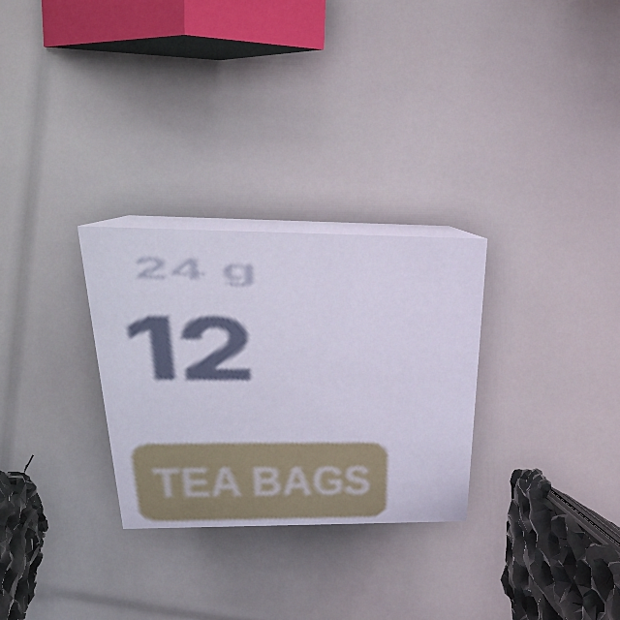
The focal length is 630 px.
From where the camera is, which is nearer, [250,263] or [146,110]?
[250,263]

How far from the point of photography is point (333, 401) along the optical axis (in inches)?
3.59

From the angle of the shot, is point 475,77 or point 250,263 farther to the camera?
point 475,77

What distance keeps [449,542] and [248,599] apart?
0.043 meters

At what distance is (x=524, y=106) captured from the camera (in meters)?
0.109

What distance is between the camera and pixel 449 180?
11.1cm

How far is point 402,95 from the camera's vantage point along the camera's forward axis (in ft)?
0.355

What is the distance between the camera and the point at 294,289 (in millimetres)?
86

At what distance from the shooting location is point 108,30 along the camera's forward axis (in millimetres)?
97

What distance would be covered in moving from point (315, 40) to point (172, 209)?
39 mm

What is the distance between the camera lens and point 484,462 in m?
0.122

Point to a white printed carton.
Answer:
[300,312]

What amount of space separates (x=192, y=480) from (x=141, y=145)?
58mm

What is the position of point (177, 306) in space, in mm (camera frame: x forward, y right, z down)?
(85, -18, 0)

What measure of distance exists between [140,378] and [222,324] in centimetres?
1.4

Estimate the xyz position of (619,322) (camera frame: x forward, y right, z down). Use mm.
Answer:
(117, 57, 2)

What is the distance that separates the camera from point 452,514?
98 mm
